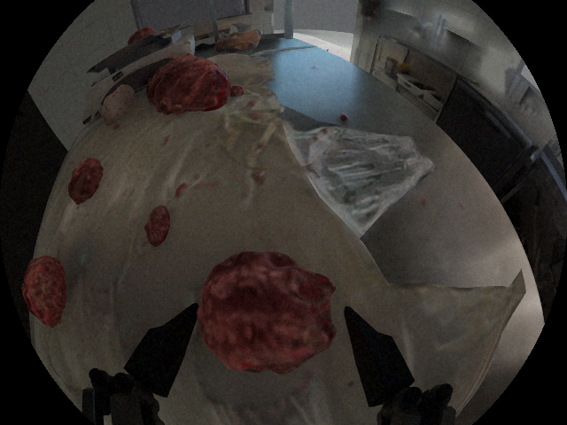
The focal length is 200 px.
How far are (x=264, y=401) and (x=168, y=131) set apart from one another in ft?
1.009

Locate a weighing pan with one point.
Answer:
(155, 36)

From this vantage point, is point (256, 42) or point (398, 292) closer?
point (398, 292)

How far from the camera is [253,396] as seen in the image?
89 millimetres

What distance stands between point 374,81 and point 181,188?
0.420 meters

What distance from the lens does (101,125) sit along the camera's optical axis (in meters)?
0.270

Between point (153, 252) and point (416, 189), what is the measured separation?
0.260 m

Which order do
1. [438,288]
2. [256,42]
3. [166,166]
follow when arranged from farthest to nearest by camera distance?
[256,42] → [166,166] → [438,288]

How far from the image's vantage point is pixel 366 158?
0.622 ft

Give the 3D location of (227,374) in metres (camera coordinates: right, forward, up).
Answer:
(-0.038, 0.097, -0.110)

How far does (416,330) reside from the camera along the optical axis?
3.76 inches

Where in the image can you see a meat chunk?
[89,169]

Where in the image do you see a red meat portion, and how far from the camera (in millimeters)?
[239, 305], 81 millimeters

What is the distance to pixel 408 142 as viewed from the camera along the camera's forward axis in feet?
0.658

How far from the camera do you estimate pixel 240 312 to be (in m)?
0.081

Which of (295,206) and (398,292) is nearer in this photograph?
(398,292)

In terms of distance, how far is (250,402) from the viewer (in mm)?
86

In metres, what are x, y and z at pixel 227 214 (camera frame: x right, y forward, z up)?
(-0.046, 0.157, -0.002)

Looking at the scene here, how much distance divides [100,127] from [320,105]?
458 millimetres

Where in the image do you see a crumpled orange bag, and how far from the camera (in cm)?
(232,44), 42.7 cm

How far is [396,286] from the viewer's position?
112mm
